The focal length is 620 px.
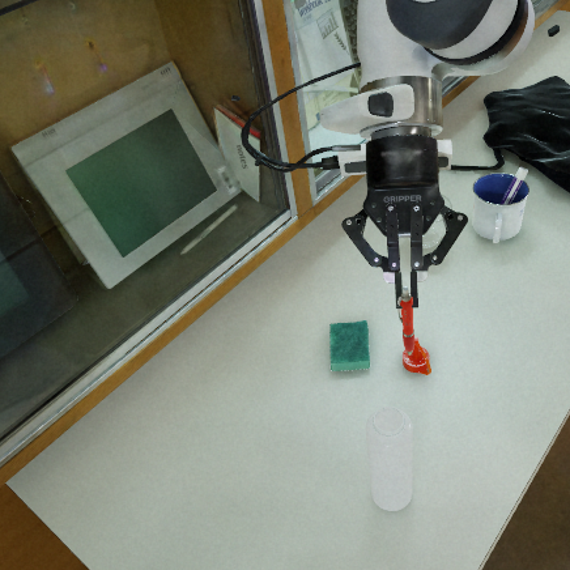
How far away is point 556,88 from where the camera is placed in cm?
140.0

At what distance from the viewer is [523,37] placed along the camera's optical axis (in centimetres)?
56.5

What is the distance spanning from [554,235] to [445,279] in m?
0.231

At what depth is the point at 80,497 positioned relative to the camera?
2.808 ft

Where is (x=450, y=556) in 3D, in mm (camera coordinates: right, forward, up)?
(196, 723, -320)

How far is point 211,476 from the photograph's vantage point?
847mm

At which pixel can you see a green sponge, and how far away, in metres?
[354,337], 0.953 metres

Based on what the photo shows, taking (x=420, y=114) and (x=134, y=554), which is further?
(x=134, y=554)

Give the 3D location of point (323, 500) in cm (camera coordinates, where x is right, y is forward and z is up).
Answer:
(5.1, 79.8, -27.5)

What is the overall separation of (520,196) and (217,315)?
1.911 feet

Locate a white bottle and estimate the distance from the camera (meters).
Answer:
[381, 449], 0.671 meters

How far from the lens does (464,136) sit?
134.8cm

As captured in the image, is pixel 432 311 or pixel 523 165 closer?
pixel 432 311

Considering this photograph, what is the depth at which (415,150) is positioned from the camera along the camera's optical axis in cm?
59.9

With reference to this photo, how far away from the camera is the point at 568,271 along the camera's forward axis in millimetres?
1015

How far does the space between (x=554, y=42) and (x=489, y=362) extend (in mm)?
1150

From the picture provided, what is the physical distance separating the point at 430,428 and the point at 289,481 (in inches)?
8.09

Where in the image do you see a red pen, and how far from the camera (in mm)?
[405,306], 624 mm

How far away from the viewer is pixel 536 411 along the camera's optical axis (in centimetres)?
83.8

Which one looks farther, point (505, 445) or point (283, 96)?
point (505, 445)
